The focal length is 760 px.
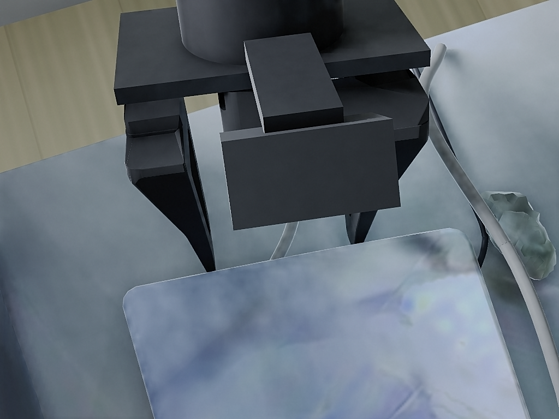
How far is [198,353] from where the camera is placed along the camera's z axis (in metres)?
0.295

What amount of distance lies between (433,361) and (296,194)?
13.9 centimetres

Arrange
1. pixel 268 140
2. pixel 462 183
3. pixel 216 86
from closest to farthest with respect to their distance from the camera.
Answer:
1. pixel 268 140
2. pixel 216 86
3. pixel 462 183

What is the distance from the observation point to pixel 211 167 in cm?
35.8

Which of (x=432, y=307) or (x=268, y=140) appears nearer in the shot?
(x=268, y=140)

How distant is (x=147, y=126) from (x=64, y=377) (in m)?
0.128

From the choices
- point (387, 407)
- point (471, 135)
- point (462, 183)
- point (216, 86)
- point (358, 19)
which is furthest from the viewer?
point (471, 135)

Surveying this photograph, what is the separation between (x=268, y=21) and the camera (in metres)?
0.236

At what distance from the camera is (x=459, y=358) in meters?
0.297

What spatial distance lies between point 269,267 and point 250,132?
0.119 metres

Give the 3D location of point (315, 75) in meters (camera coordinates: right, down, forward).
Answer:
(0.010, -0.036, 0.202)

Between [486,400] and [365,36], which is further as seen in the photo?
[486,400]

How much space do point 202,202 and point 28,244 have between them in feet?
0.299

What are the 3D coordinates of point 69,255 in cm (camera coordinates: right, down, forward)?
(-9.6, 2.1, 34.5)

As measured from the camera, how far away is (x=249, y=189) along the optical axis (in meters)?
0.184

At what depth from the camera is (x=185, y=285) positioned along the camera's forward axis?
302 millimetres

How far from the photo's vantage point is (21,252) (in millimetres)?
345

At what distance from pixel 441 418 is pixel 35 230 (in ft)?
0.644

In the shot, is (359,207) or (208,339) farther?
(208,339)

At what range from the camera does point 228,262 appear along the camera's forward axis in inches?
13.57

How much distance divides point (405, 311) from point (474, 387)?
1.52 inches

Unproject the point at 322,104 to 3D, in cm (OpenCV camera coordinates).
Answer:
(1.1, -2.6, 18.8)

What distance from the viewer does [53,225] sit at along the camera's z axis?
13.72 inches
